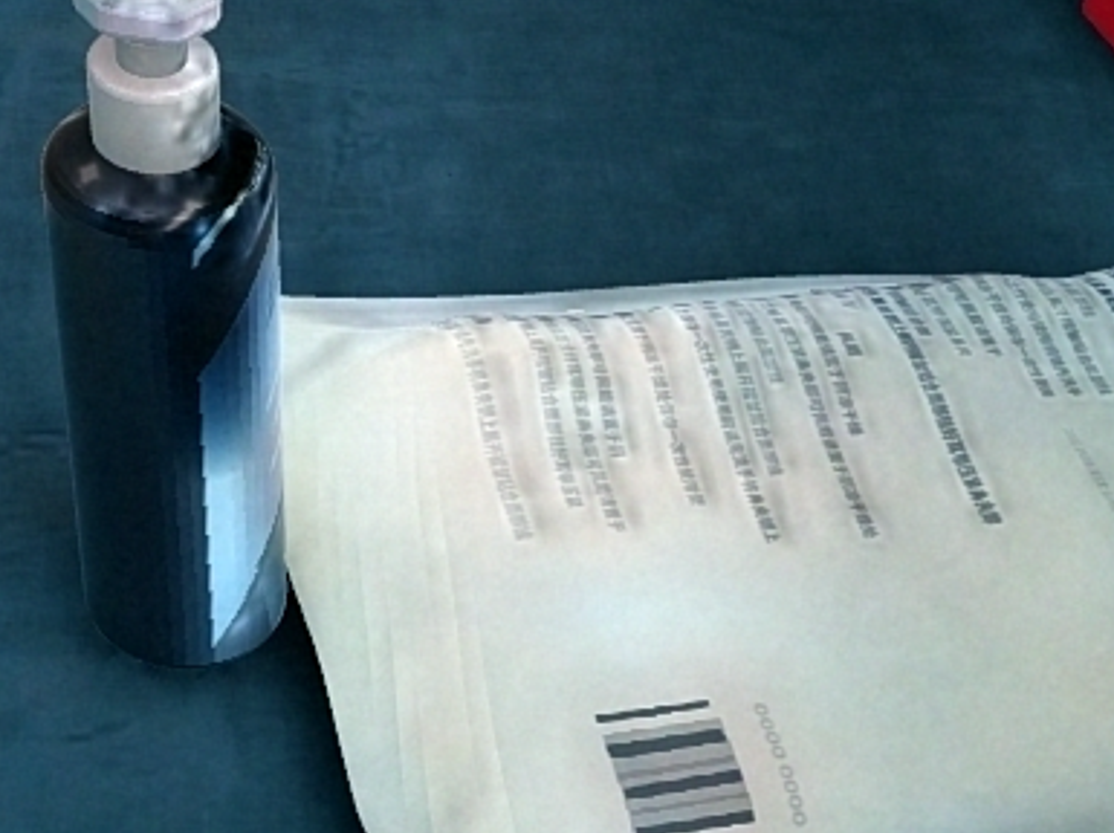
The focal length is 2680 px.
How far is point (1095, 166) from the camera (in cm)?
76.2
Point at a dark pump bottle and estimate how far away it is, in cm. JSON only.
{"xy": [175, 493], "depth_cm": 55.2}
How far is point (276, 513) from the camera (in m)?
0.58
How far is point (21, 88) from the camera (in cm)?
75.0
